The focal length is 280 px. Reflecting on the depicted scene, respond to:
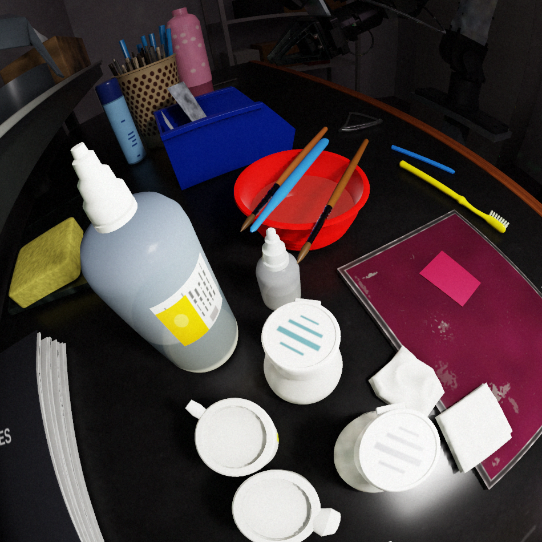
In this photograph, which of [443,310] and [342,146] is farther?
[342,146]

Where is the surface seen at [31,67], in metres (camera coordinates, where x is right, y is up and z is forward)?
(-0.436, 0.369, 0.279)

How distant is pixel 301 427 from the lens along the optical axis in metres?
0.155

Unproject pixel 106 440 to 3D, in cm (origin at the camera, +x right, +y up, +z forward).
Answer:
(-12.2, -12.4, 15.6)

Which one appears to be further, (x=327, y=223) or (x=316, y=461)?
(x=327, y=223)

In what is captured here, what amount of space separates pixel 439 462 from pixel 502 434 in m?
0.047

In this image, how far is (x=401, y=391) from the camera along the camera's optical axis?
150 mm

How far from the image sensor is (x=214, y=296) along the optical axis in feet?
0.480

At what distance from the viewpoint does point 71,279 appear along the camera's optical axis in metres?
0.241

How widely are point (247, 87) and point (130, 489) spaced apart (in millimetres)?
742

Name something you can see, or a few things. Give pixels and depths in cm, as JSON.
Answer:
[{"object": "blue bin", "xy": [244, 124], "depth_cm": 29.5}, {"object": "large clear liquid bottle", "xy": [133, 278], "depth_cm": 9.9}, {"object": "magenta rectangular sheet", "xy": [492, 331], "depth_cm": 16.5}, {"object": "white square cloth", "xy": [473, 427], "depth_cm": 12.3}]

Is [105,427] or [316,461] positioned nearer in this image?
[316,461]

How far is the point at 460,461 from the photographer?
114mm

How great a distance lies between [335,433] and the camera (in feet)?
0.492

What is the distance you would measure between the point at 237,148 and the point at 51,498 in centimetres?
38.6

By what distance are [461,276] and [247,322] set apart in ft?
0.590

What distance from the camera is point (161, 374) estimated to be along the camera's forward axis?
7.36 inches

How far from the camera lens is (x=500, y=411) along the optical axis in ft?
0.409
